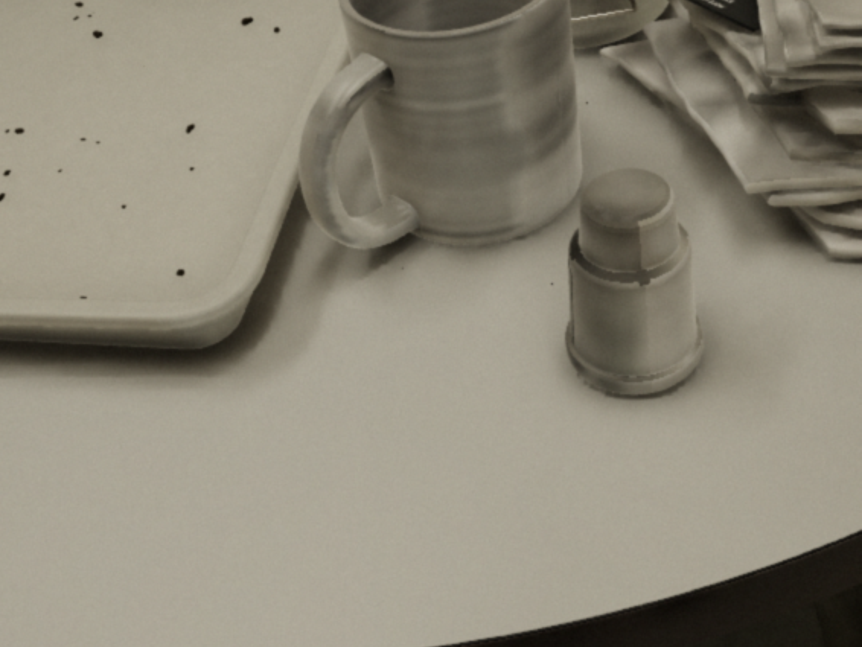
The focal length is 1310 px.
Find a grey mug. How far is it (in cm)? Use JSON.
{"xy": [501, 46], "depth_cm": 44.2}
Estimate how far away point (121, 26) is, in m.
0.658
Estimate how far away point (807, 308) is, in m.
0.447
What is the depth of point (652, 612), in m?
0.375
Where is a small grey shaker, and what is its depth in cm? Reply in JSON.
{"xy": [649, 350], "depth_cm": 41.8}
